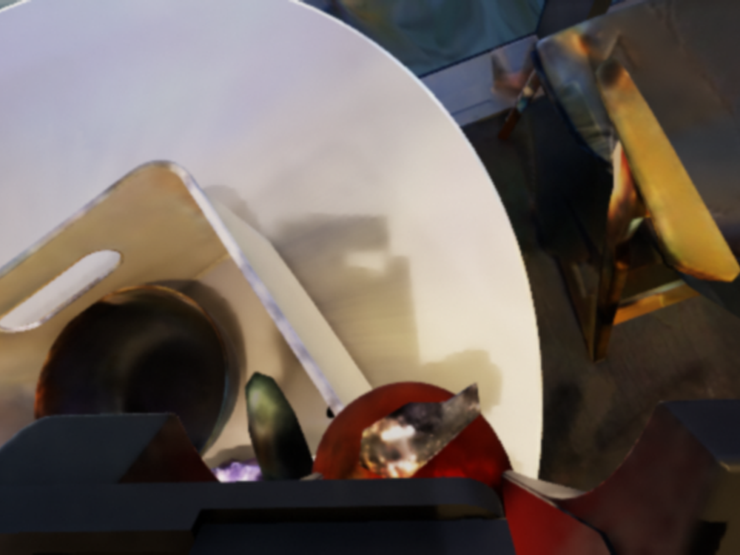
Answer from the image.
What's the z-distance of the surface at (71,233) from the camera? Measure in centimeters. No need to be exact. around 28 centimeters
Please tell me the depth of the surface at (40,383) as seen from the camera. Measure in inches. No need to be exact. around 14 inches
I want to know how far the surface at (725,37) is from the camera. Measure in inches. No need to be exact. around 30 inches
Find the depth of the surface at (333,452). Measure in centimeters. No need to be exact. around 13 centimeters
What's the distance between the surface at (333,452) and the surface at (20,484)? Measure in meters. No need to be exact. around 0.09 meters
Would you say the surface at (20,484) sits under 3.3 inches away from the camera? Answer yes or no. yes
